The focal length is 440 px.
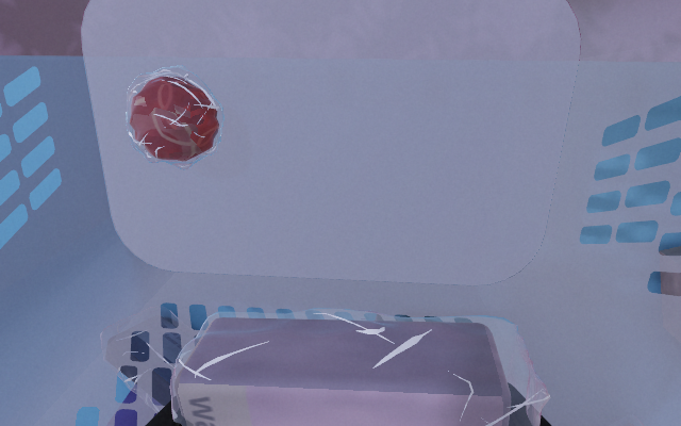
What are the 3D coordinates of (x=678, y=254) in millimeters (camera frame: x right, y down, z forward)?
(168, 20, 216)

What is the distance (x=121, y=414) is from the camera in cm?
22.5

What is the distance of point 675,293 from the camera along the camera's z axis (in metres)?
0.218

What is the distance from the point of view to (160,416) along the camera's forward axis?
85 millimetres

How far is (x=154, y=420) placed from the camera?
3.31 inches

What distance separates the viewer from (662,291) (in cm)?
23.0

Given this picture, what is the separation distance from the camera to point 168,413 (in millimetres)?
86

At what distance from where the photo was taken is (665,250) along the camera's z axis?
22.1 cm

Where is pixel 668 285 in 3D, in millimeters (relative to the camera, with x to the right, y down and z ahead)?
(167, 37, 222)

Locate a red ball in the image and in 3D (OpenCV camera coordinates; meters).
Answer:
(160,112), at (-0.072, -0.040, 0.174)

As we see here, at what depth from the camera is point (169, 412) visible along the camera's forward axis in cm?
8.6
